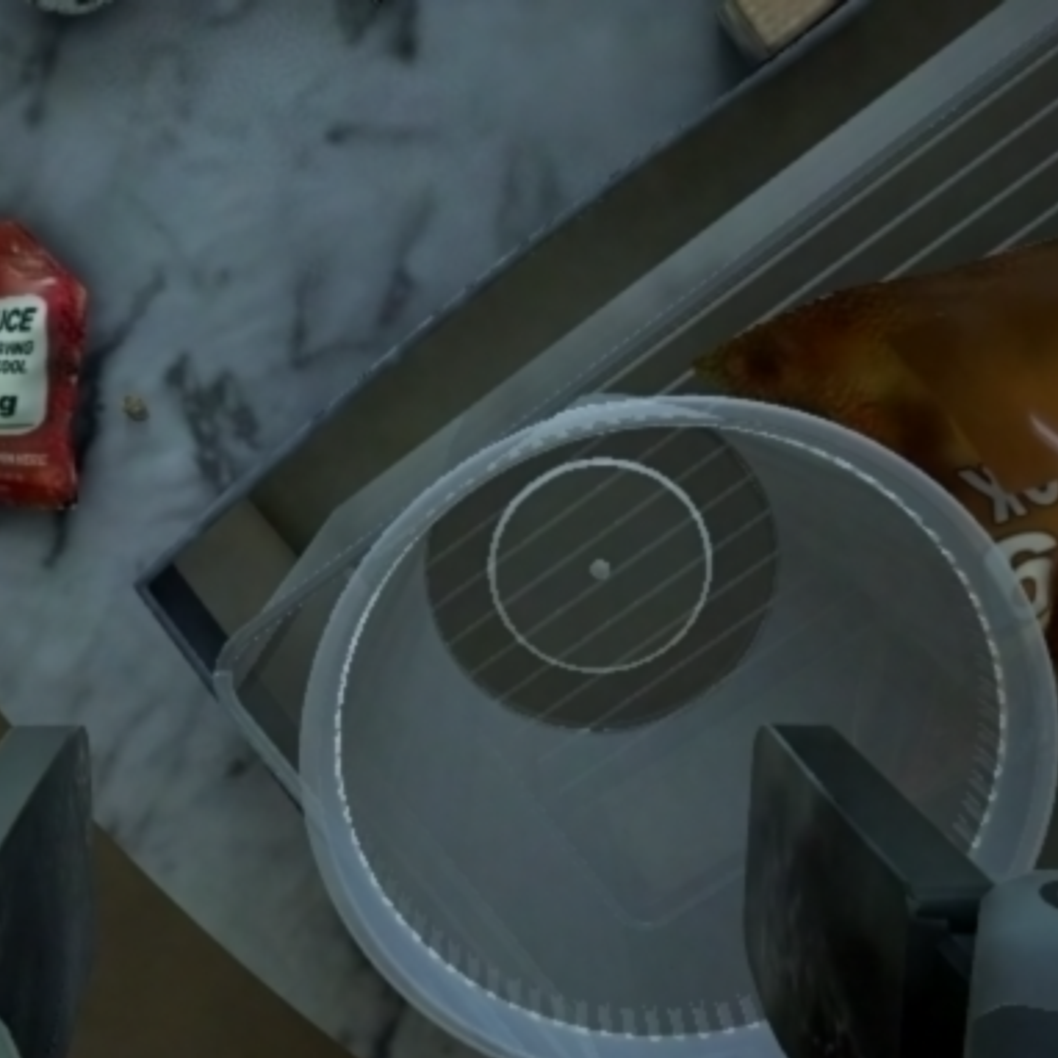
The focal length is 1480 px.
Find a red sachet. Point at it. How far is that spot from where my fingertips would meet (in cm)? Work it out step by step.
Where the fingertips would meet: at (415, 819), depth ≈ 13.4 cm
Red sachet: at (37, 317), depth ≈ 35.8 cm
Ahead = object depth − fingertip depth = 35.8 − 13.4 = 22.4 cm
Right of the fingertips ≈ -8.3 cm
Down from the fingertips ≈ -8.8 cm
Straight-line distance = √(ahead² + right² + down²) = √(22.4² + (-8.3)² + (-8.8)²) = 25.5 cm
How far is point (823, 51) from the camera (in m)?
0.34
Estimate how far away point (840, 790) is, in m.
0.11
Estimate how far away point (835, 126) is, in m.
0.34
